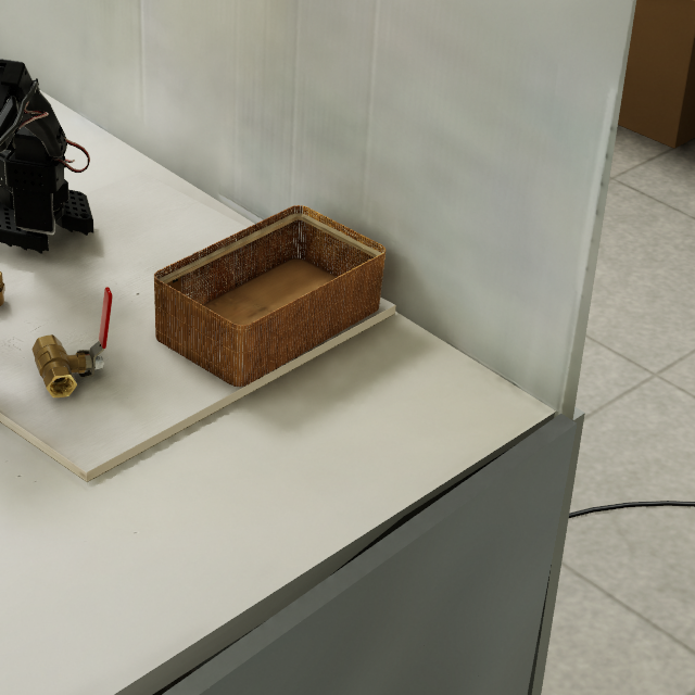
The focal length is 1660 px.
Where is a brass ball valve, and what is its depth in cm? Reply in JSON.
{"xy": [52, 369], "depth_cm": 147.4}
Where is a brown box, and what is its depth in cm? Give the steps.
Position in the image: (304, 266)
Edge pixels: (166, 346), (375, 241)
Size in the image = √((375 − 166)² + (346 − 241)²) = 234 px
Physical size ≈ 22.9 cm
Depth = focal length × physical size / size in the image = 1660 × 22.9 / 234 = 162.5 cm
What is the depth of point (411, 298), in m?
1.621
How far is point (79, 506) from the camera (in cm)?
138.2
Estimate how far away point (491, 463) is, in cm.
145.3
